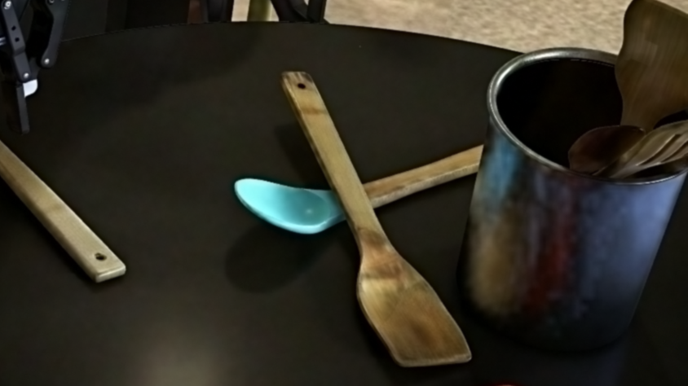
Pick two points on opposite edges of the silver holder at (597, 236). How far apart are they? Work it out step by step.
True size ≈ 20.7 cm
Edge pixels: (549, 350), (601, 51)
Apparent size = √((601 − 549)² + (350 − 51)²) = 303 px
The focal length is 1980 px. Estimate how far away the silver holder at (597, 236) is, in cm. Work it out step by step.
Distance from the camera = focal length × true size / apparent size = 1980 × 20.7 / 303 = 135.3 cm
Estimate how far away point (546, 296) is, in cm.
130.7
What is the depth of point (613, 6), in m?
3.172
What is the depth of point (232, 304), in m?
1.333
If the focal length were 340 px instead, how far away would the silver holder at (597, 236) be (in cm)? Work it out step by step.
Distance from the camera = focal length × true size / apparent size = 340 × 20.7 / 303 = 23.2 cm
